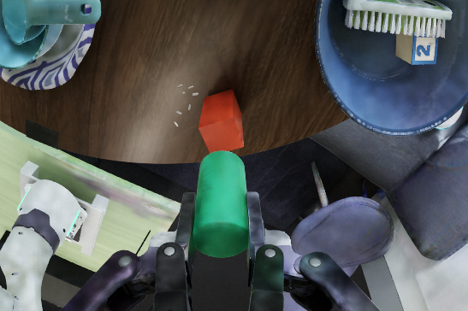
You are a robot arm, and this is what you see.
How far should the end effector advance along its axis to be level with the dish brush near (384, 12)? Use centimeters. Approximately 10.1 cm
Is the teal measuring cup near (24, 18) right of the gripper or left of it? Left
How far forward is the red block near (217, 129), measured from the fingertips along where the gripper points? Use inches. Approximately 3.1 in
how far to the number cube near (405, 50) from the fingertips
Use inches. Approximately 8.5 in
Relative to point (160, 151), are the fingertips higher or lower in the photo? Lower
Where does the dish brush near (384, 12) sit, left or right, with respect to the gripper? Right
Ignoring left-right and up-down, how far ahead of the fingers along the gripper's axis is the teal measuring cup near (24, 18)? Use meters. Approximately 0.126 m
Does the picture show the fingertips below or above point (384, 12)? Below
